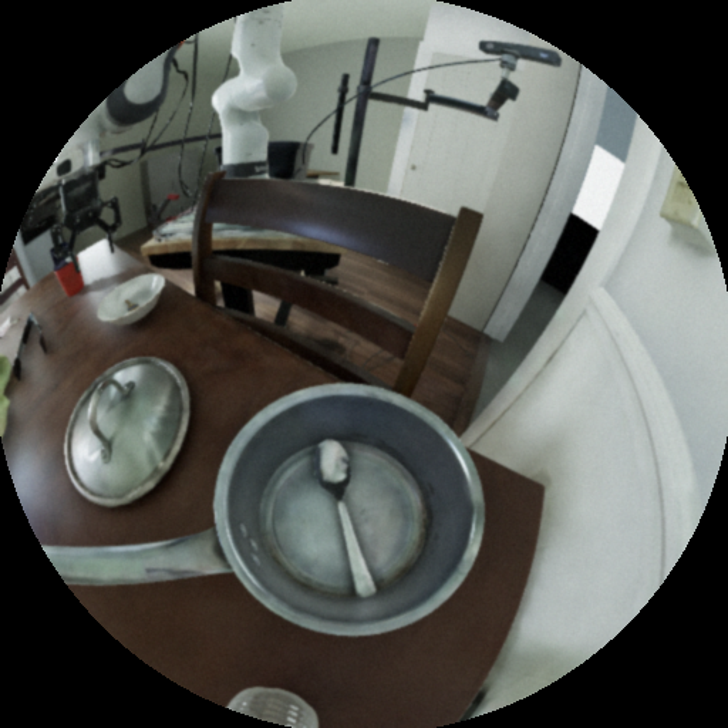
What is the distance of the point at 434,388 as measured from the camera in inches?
52.34

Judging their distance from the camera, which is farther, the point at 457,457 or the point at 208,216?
the point at 208,216

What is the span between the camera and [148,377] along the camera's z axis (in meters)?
0.226

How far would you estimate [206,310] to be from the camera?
33.3 cm

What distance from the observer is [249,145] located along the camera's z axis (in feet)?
1.245

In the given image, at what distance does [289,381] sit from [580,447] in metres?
0.343

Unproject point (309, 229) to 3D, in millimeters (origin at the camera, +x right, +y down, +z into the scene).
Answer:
(-70, -171, 289)

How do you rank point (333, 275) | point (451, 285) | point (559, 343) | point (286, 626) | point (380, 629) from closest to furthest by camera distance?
1. point (380, 629)
2. point (286, 626)
3. point (451, 285)
4. point (559, 343)
5. point (333, 275)

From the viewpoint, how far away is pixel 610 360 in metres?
0.200

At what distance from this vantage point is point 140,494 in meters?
0.143

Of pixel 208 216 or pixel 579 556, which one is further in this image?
pixel 208 216

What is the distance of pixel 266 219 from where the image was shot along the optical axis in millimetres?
300

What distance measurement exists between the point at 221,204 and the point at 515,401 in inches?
26.45

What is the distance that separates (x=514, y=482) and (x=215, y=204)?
0.553 m

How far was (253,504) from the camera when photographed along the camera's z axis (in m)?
0.151

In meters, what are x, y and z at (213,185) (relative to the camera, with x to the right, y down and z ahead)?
(-0.240, -0.286, 0.289)

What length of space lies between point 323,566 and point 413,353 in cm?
22.3
